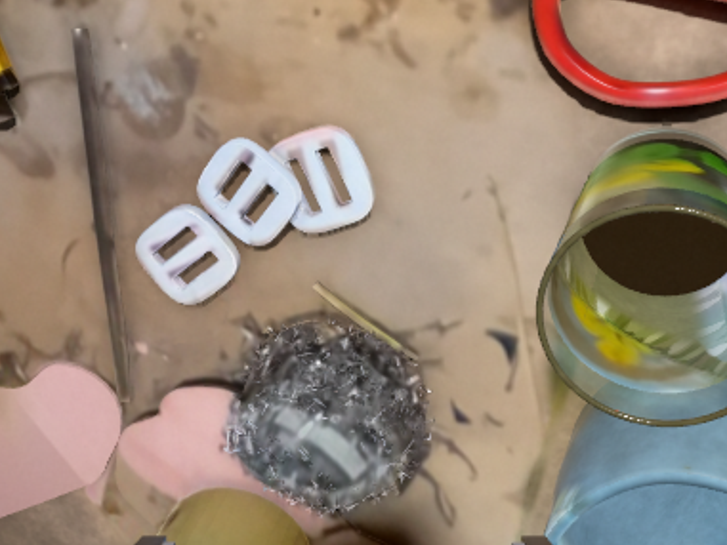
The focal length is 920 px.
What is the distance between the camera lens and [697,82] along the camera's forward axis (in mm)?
296

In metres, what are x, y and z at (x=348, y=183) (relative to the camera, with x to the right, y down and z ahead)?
(-0.006, -0.034, 0.350)

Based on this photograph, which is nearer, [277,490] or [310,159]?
[310,159]

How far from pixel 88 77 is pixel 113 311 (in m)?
0.10

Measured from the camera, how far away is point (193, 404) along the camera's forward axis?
42.0 cm

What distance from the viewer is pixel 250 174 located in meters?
0.35

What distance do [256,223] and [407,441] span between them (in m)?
0.11

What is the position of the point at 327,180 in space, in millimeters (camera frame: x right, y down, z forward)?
(-14, -35, 353)

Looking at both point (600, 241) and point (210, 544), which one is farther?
point (210, 544)

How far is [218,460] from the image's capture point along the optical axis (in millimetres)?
431

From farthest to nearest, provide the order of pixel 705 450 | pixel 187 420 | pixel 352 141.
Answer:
pixel 187 420 > pixel 352 141 > pixel 705 450

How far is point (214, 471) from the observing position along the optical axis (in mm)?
435

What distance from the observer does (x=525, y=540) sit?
169 mm

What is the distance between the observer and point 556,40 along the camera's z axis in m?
0.30

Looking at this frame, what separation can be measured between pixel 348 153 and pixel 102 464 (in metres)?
0.21

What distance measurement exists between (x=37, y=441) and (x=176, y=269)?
13.7 cm

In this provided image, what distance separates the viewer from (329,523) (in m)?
0.43
